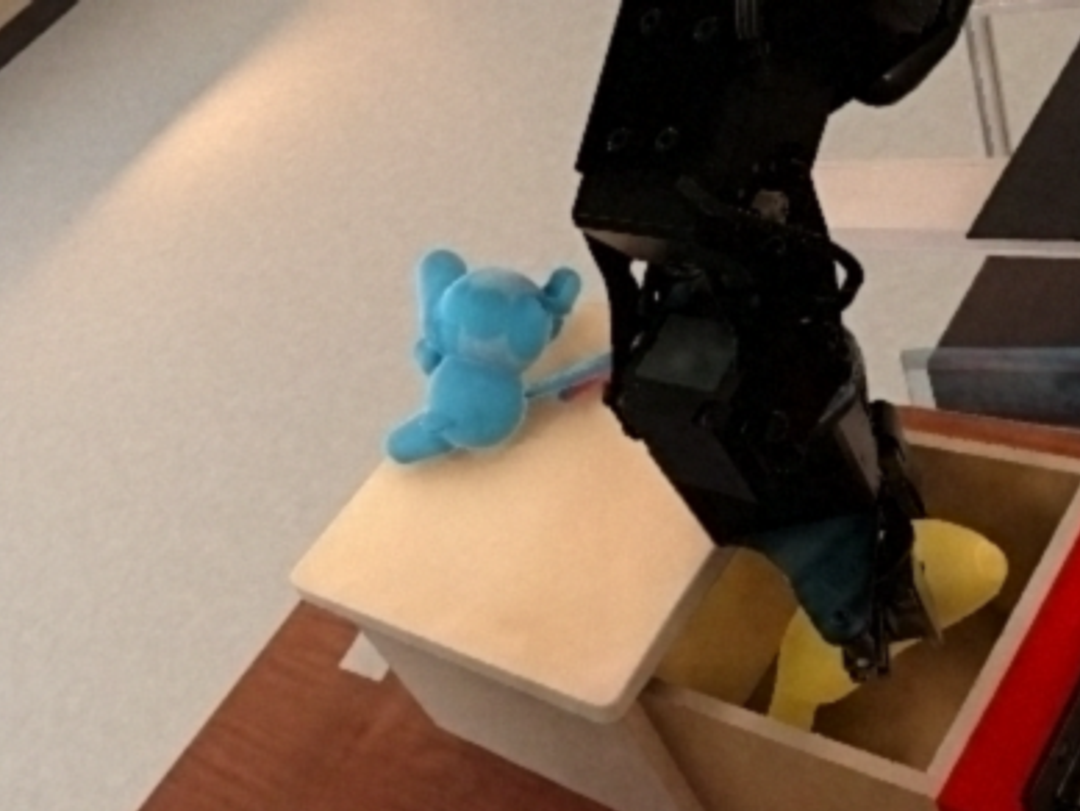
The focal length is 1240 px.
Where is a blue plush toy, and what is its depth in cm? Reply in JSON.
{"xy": [490, 406], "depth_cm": 41.7}
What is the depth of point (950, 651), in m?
0.420
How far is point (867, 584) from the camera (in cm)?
30.9
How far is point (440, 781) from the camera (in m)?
0.486
